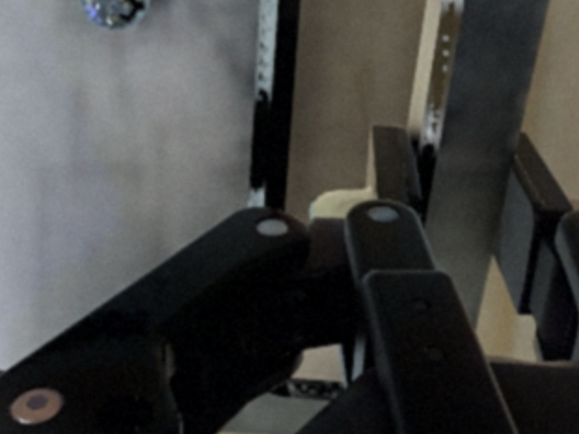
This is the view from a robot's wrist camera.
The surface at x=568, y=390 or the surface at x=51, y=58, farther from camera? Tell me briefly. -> The surface at x=51, y=58, I'd say.
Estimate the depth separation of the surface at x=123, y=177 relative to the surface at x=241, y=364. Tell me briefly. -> Roughly 23mm.
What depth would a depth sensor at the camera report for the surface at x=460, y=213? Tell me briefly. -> Roughly 153mm from the viewpoint.
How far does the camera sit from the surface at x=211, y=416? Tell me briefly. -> It's 113mm away.
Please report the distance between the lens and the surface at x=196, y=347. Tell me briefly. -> It's roughly 103mm from the lens.
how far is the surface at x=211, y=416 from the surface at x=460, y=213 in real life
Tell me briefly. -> Straight line: 67mm.
